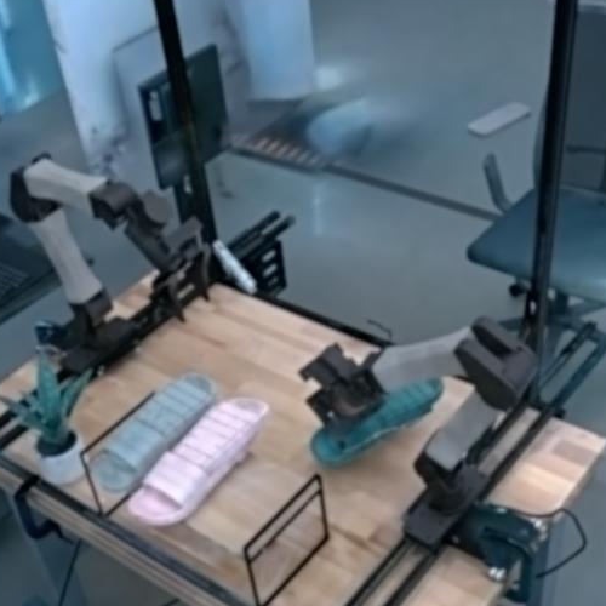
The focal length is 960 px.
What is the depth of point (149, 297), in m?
1.866
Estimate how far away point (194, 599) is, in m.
1.730
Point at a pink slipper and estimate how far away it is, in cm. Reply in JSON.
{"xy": [148, 509], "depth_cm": 167.1}
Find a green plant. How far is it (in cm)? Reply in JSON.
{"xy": [64, 440], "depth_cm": 194.1}
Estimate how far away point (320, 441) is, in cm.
191.3
